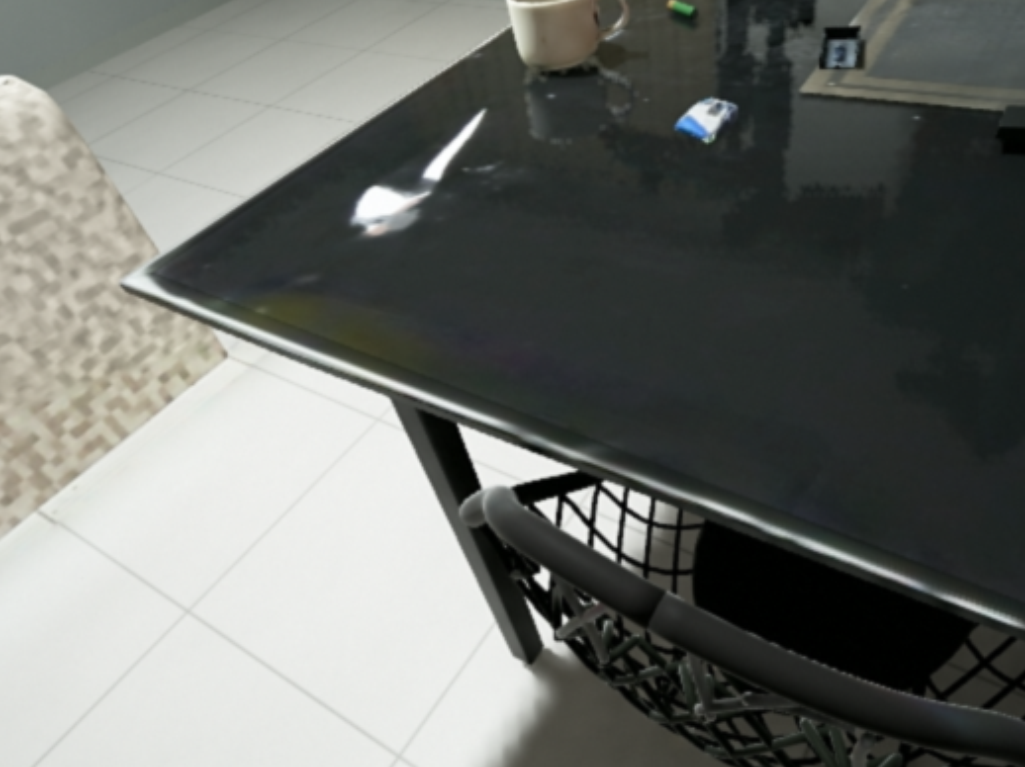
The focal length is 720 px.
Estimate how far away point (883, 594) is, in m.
0.697
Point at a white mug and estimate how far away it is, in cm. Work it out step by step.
Position in the image: (566, 8)
Edge pixels: (512, 31), (629, 7)
Size in pixels = sqrt((629 - 512)^2 + (31 - 7)^2) = 119 px
Physical size: about 11.5 cm
Distance = focal length * physical size / size in pixels = 720 * 11.5 / 119 = 69.6 cm
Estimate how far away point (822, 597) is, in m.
0.703
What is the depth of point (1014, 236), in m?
0.474
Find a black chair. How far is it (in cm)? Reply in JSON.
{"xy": [853, 661], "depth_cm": 66.0}
